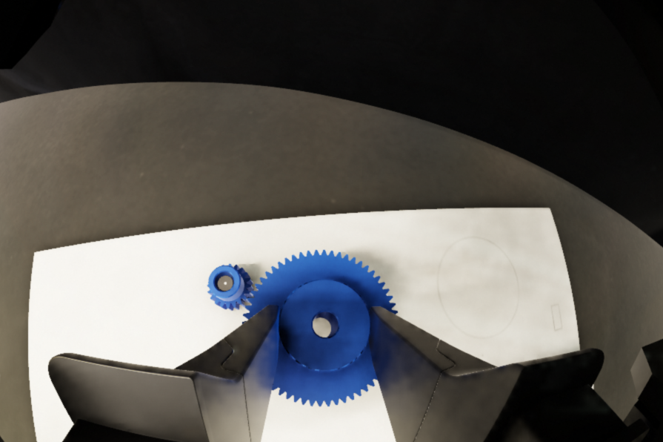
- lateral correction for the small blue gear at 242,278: Left
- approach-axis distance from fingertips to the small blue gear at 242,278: 3.8 centimetres
